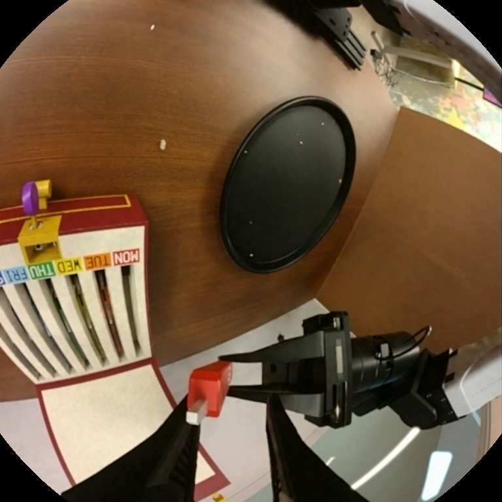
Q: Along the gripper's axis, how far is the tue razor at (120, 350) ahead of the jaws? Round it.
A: Depth-wise, along the approach, the tue razor at (120, 350) lies in front of the fingers by 13 cm.
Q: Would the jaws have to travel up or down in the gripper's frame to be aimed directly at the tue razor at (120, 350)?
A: For pointing at the tue razor at (120, 350), the required vertical shift in the gripper frame is down.
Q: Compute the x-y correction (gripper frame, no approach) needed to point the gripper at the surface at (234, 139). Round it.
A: In the gripper's frame, pointing the fingers straight at the surface at (234, 139) calls for a shift of 1 cm left and 16 cm up.
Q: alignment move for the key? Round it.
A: Pointing the fingers straight at the key calls for a shift of 16 cm left and 10 cm up.
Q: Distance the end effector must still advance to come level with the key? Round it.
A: In the pointing direction, the distance still to close between the jaws and the key is 5 cm.
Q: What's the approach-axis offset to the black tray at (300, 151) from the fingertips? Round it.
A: The axial distance from the jaws to the black tray at (300, 151) is 31 cm.
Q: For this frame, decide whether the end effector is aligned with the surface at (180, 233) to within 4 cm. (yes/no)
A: no
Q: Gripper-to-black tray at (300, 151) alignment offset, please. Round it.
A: The horizontal and vertical correction to target the black tray at (300, 151) is 9 cm right and 16 cm up.
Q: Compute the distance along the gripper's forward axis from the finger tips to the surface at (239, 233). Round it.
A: Measured along the approach axis, the fingertips are short of the surface at (239, 233) by 29 cm.
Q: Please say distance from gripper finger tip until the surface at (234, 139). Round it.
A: Distance from the claw tips to the surface at (234, 139) is estimated at 28 cm.
